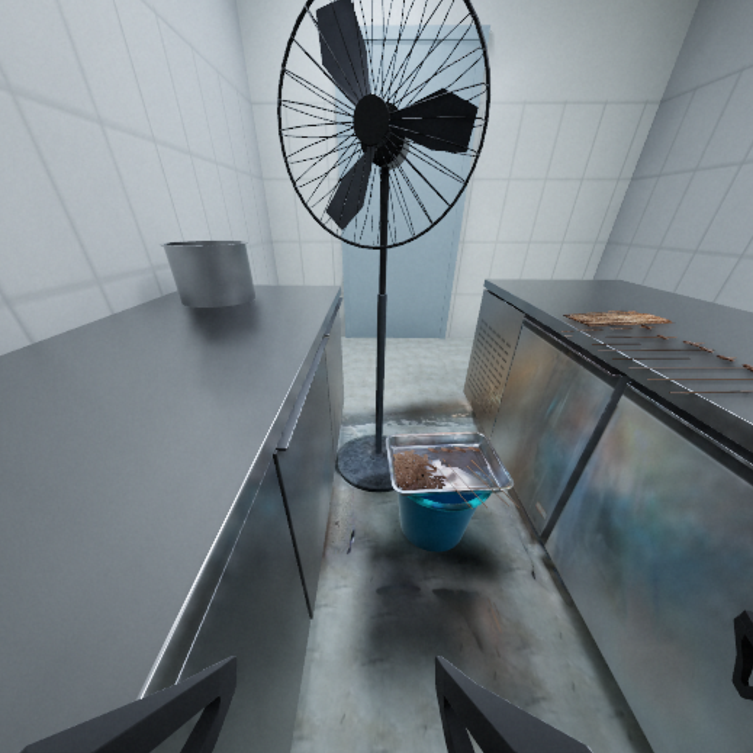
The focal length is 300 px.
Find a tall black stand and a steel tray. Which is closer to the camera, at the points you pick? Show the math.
Tall black stand: pixel (450, 128), depth ≈ 74.9 cm
Steel tray: pixel (505, 480), depth ≈ 99.5 cm
Comparison: 74.9 < 99.5
Answer: tall black stand
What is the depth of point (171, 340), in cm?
81.5
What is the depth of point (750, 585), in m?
0.490
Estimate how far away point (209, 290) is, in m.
1.085
